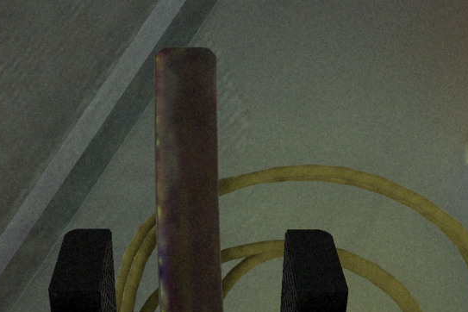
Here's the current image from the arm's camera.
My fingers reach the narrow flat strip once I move 0.2 in to the left, 0.4 in up and 1.2 in forward.
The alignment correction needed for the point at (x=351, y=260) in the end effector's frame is 1.3 in to the right and 0.6 in down.
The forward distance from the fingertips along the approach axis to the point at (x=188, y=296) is 0.6 in.
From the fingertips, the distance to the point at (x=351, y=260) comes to 1.8 in.
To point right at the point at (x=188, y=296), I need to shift 0.1 in to the left and 0.6 in down.
